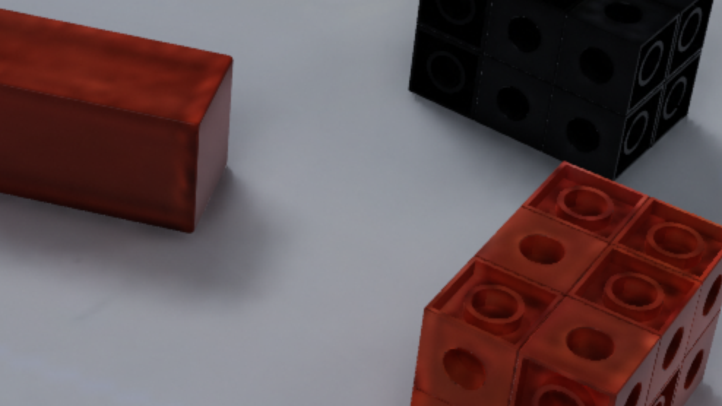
- the surface at column 518, row 189 or the surface at column 437, row 300 nearer to camera
= surface at column 437, row 300
- the surface at column 550, row 400 or the surface at column 434, row 46 nearer to camera
= surface at column 550, row 400
- the surface at column 545, row 78 or the surface at column 656, row 231 nearer to camera
= surface at column 656, row 231
- Compute the depth of the smooth red block seen at column 84, row 104 in camera coordinates. Answer in cm. No need to be exact.
= 41
